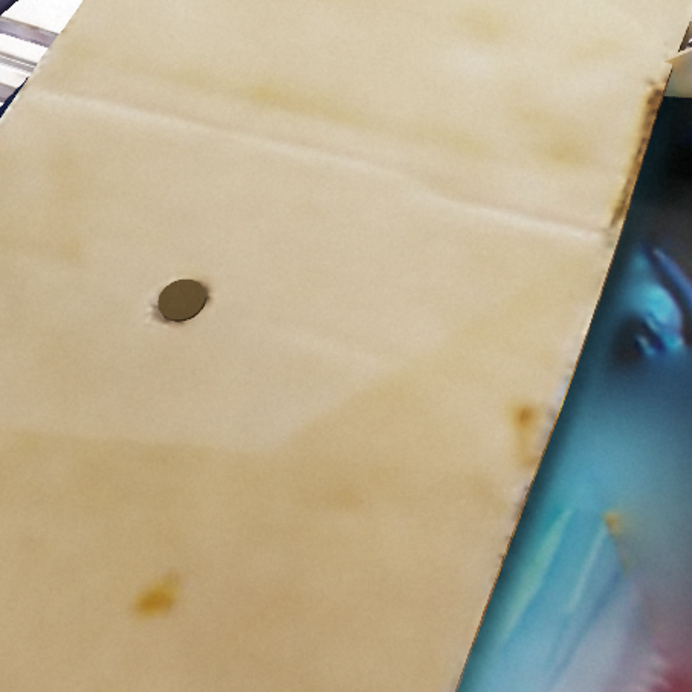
> Find the depth of pixel (338, 304).
~506 mm
> If I'm looking through this camera, how far away is pixel (318, 368)?
~493 mm
> what depth is pixel (399, 616) at
~440 mm
